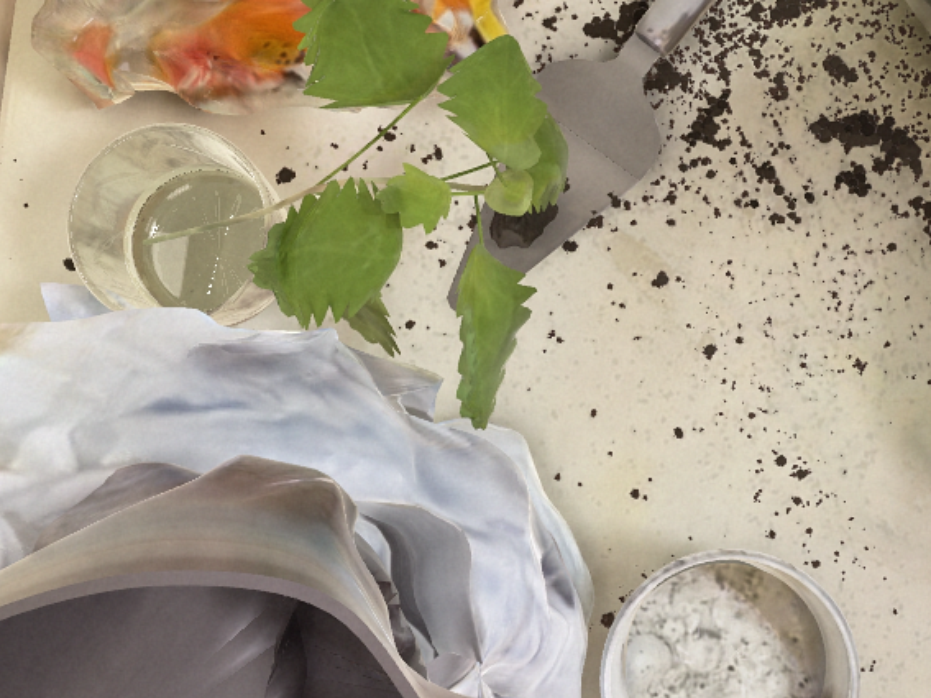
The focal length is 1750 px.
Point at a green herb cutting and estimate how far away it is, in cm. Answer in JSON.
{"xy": [362, 238], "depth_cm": 55.2}
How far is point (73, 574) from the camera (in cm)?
39.1
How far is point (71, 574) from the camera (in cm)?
39.1
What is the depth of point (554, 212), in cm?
74.5
